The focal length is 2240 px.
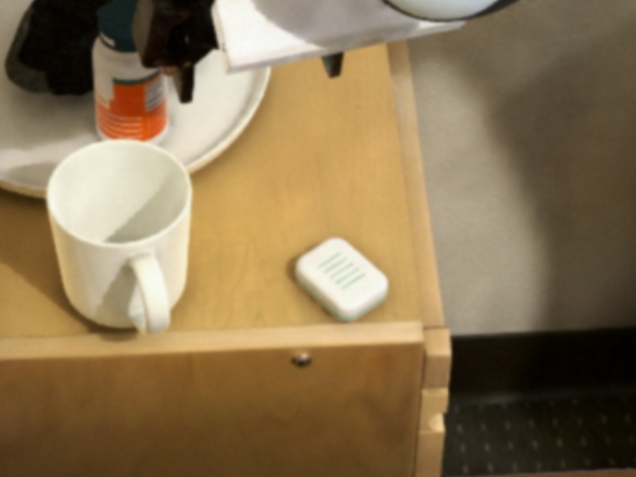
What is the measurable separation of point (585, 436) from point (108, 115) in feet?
3.009

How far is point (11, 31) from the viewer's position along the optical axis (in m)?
1.642

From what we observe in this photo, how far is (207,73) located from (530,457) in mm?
807

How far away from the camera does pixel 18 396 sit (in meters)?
1.481

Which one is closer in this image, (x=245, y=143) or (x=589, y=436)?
(x=245, y=143)

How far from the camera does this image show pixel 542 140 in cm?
204.8

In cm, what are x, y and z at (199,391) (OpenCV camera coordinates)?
(-7.9, 10.2, 149.1)

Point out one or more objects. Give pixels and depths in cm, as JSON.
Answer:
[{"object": "white rounded box", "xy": [345, 272], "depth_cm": 148.4}, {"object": "white cup", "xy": [113, 199], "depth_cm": 148.1}]

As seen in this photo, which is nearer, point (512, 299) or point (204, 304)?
point (204, 304)

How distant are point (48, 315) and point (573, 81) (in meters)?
0.683

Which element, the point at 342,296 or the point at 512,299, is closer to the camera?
the point at 342,296

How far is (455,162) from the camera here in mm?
2061

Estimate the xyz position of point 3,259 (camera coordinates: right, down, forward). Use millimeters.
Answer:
(-211, 14, 1508)

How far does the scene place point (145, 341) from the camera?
4.796 feet

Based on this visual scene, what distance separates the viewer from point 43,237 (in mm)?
1522

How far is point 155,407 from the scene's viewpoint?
1500mm

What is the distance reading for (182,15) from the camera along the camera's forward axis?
1.250 m

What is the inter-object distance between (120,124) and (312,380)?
224 millimetres
